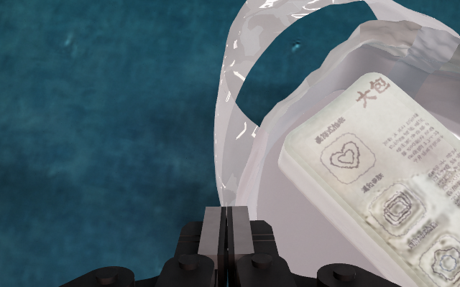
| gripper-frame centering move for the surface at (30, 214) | left: 21.9 centimetres, down: 13.6 centimetres |
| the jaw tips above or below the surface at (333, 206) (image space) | below |
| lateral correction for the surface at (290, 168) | right |
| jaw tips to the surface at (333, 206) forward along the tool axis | 23.5 centimetres |
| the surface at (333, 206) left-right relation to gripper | right |
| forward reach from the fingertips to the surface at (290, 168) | 28.2 centimetres |
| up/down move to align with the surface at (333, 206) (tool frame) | down: 7.8 centimetres |
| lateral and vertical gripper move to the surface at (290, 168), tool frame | right: 5.7 centimetres, down: 5.9 centimetres |
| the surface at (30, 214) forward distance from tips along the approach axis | 36.1 centimetres |
